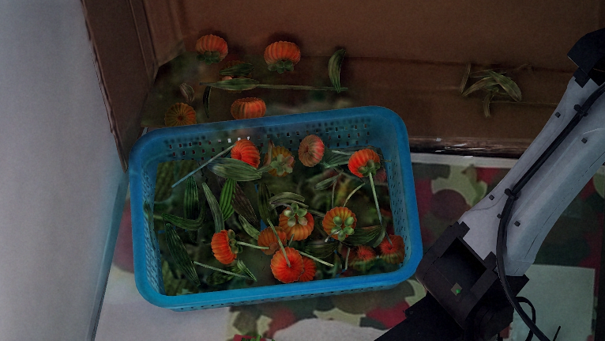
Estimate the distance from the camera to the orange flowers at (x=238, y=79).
2.37 m, roughly.
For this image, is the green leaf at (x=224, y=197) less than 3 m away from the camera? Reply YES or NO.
YES
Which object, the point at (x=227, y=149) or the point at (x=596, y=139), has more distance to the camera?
The more distant is the point at (x=227, y=149).
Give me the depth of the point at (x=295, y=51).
Looks like 2.38 m.
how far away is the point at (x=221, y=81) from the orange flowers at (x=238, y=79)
Somewhere around 0.02 m.
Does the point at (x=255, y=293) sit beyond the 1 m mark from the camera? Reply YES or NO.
YES
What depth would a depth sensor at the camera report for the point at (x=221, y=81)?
Approximately 2.38 m.
